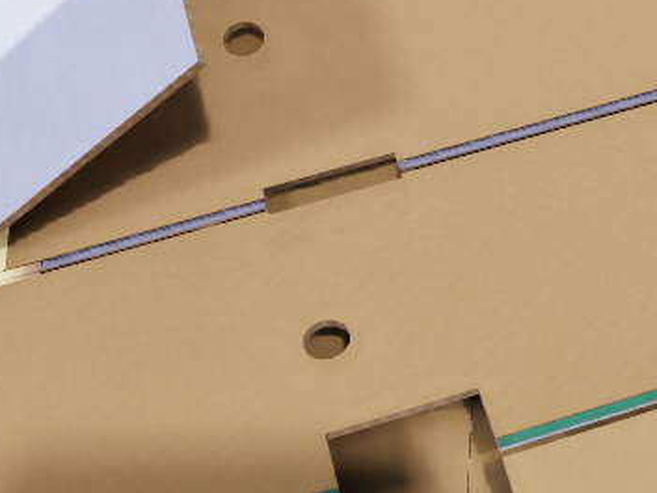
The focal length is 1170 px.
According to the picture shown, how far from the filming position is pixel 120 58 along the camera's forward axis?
0.933 feet

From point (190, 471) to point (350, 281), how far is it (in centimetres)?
6.1

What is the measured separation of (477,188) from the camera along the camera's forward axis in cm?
30.8

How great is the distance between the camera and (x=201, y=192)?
0.321 metres

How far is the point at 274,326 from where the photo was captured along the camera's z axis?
29.2 cm

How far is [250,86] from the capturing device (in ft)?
1.093

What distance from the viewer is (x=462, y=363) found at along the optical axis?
27.5 cm

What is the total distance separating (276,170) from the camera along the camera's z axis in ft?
1.054

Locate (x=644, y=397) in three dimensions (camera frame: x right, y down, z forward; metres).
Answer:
(0.073, 0.035, 0.264)

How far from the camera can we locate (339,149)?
32.2 cm

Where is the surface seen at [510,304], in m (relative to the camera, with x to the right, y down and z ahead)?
(0.045, 0.014, 0.283)

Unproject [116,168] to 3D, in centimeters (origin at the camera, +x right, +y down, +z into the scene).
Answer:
(-5.7, -2.1, 32.7)

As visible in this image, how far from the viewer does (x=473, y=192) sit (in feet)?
1.008
